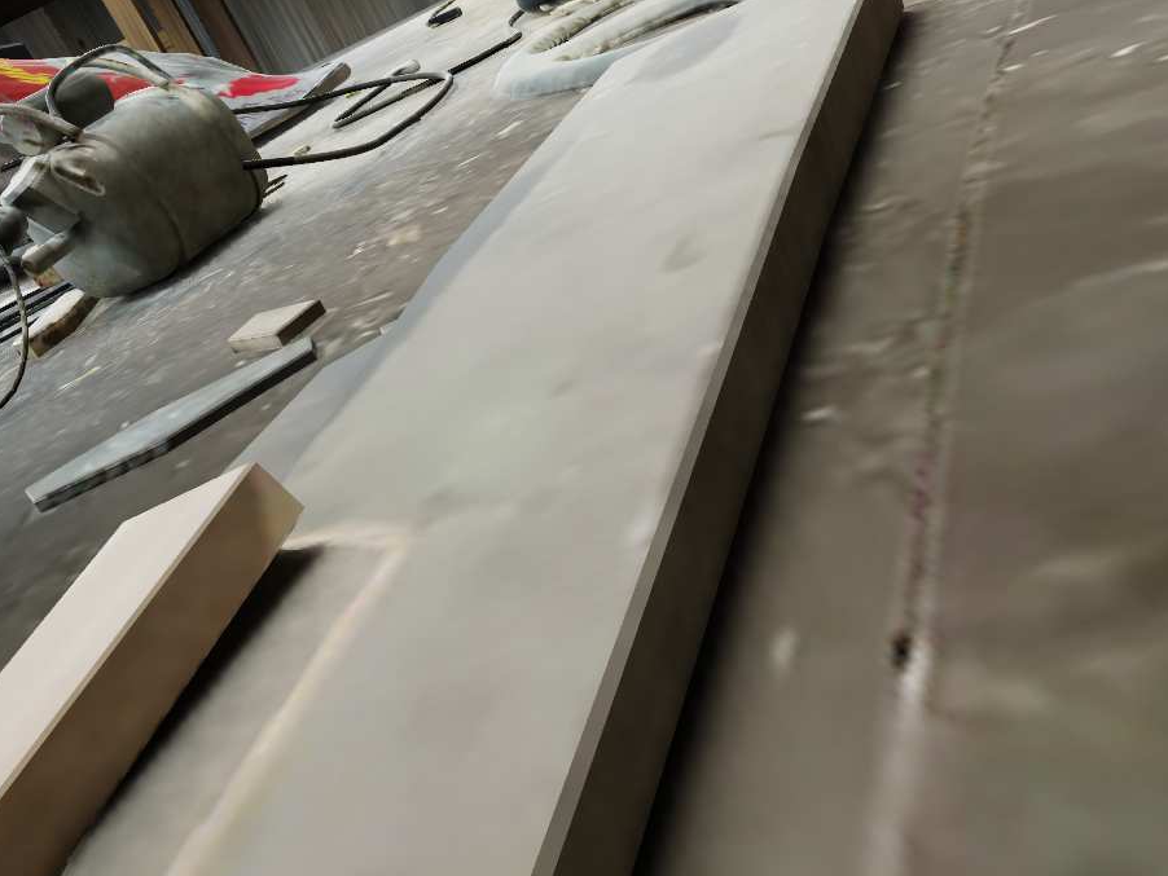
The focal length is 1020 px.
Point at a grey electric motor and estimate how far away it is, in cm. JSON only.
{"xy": [159, 190], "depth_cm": 72.5}
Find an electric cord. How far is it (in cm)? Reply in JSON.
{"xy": [271, 162], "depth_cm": 78.2}
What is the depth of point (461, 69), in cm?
109.6
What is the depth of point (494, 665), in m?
0.18
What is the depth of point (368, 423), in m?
0.30
